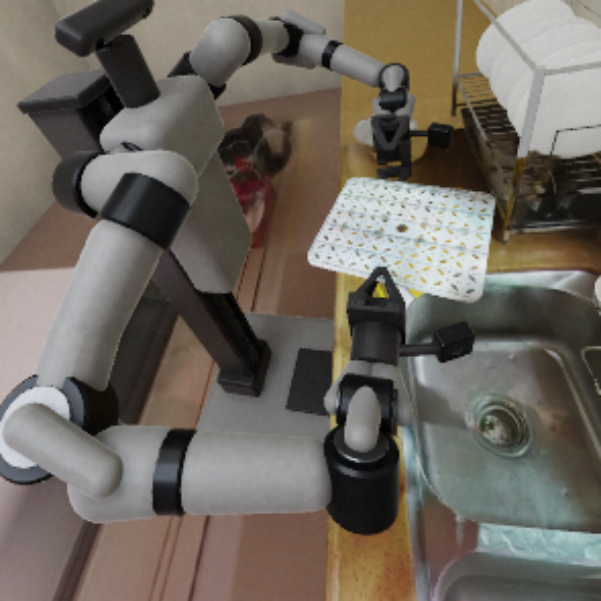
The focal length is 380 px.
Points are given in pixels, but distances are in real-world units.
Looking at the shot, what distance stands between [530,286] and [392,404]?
0.49 m

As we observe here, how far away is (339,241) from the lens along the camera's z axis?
0.58 metres

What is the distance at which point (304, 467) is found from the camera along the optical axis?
0.36 metres

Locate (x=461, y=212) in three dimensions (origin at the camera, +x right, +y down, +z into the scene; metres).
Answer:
(0.242, -0.154, 0.572)

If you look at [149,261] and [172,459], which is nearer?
[172,459]

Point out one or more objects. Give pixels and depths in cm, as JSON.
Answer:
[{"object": "white sink grid", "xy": [424, 229], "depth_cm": 56.8}]

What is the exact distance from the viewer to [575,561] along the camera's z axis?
548 millimetres

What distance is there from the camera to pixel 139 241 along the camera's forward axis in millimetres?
396

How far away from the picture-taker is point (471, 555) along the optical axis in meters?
0.57

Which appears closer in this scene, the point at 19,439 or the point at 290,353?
the point at 19,439

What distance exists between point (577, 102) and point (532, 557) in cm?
61.5

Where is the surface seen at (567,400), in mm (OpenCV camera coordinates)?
(487, 150, 789)

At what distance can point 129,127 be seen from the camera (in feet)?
1.56

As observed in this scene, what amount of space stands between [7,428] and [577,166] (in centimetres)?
105.7

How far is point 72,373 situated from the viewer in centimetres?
37.3

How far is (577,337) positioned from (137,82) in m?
0.89

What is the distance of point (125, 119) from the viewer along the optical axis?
0.49 meters

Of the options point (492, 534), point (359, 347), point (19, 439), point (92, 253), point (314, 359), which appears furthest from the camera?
point (314, 359)
